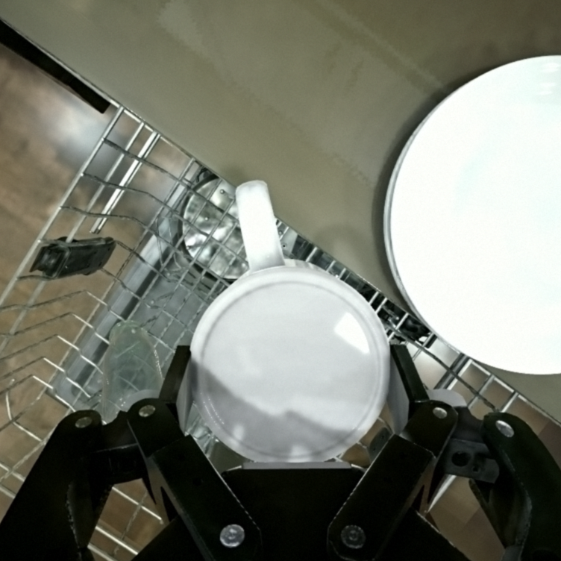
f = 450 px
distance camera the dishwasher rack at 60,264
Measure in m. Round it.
~0.51m
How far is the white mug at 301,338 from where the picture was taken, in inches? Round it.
~7in
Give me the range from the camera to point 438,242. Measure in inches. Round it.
~12in
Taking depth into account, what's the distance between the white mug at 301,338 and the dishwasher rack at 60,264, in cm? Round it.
~42cm
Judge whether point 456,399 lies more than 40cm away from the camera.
no
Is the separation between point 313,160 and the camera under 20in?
yes
